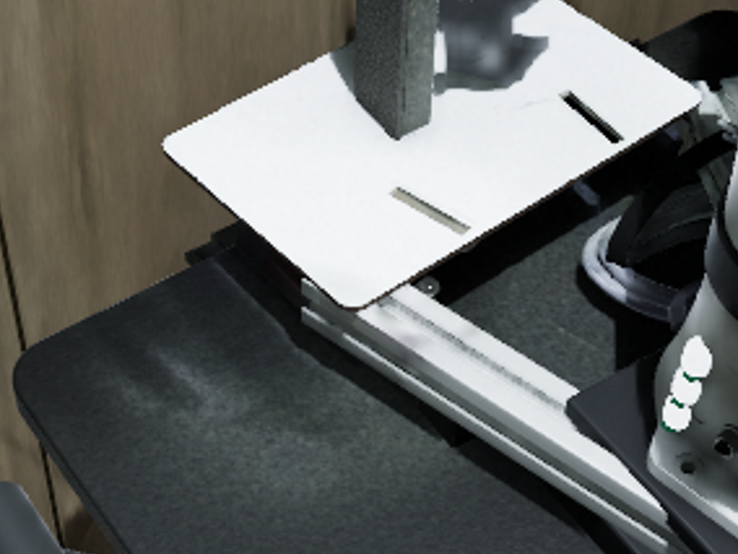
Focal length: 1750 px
how far the spot at pixel (x=235, y=118) from the spot at pixel (x=172, y=407)
[inches] Reply in plain English.
It comes to 8.0 inches.
Depth estimate for the spot at pixel (x=42, y=531), please. [inches] Reply in plain English.
27.5 inches or so.
How far is the spot at pixel (x=466, y=94) from me, looking through this camera? [inches] Reply in plain English.
It's 45.6 inches away.
Tell me the distance between the spot at pixel (x=487, y=503) and the spot at pixel (x=466, y=94). [inches] Reply in plain English.
Straight line: 11.3 inches.
Compute the depth of the spot at pixel (x=172, y=407) in camera coordinates. [inches] Reply in plain English.
The camera is 41.9 inches from the spot at pixel (x=172, y=407).
how far away is the spot at pixel (x=515, y=71) from the camera in this shot
[inches] Reply in plain English.
It's roughly 46.2 inches from the lens.
